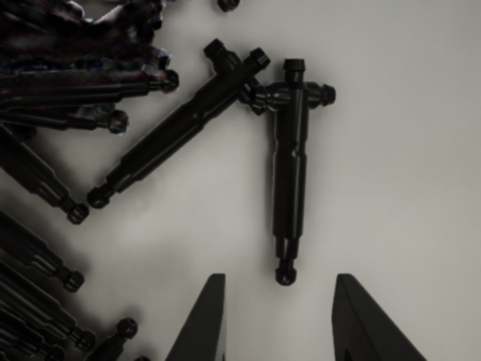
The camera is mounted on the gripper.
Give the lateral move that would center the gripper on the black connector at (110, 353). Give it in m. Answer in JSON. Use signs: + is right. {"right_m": -0.043}
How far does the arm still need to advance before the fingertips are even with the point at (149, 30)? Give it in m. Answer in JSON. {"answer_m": 0.045}
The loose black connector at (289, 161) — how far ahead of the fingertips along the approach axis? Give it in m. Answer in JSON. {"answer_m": 0.029}
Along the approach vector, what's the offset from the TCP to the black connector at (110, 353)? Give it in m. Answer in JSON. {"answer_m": 0.010}
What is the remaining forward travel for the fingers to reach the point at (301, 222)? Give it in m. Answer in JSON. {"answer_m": 0.024}
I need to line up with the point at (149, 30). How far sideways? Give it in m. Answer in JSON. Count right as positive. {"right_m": -0.030}
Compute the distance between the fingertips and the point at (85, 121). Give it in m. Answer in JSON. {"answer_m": 0.058}
